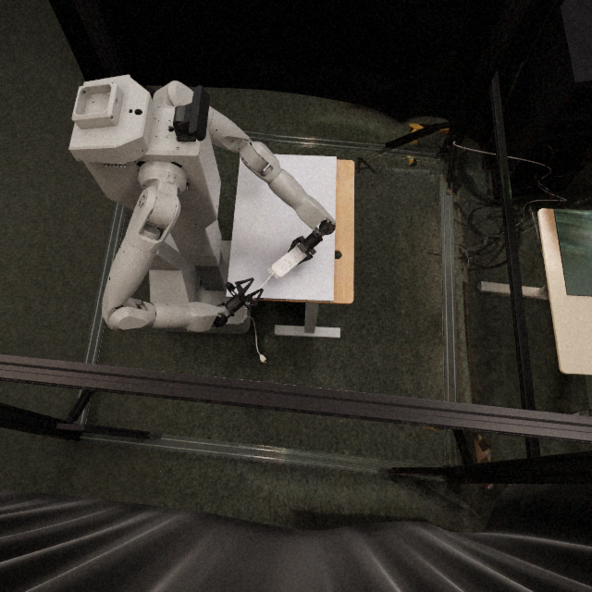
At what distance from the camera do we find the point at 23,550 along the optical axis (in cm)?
147.6

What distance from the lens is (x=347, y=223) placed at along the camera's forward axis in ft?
8.123

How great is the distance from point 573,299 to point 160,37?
288.8 cm

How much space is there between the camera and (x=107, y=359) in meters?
2.866

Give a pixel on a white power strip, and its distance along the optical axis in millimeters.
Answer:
(295, 258), 2286 millimeters

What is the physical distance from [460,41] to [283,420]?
2.435 meters

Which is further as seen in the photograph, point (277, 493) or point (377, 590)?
point (277, 493)

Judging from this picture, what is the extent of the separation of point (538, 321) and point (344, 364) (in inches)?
46.88

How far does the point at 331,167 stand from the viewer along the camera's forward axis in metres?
2.569

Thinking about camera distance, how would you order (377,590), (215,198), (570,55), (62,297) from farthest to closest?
(62,297) → (570,55) → (215,198) → (377,590)

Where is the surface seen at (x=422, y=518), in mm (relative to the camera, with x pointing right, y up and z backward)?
(653, -1150, -2574)

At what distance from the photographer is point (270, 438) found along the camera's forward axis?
8.898 feet

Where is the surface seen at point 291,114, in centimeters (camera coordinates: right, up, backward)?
(-2.9, 127.3, -348.8)

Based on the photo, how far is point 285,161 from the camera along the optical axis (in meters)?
2.583

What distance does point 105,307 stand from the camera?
172.5 cm

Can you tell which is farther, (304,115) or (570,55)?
(304,115)

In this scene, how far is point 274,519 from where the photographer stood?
2.570 metres

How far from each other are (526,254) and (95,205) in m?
2.759
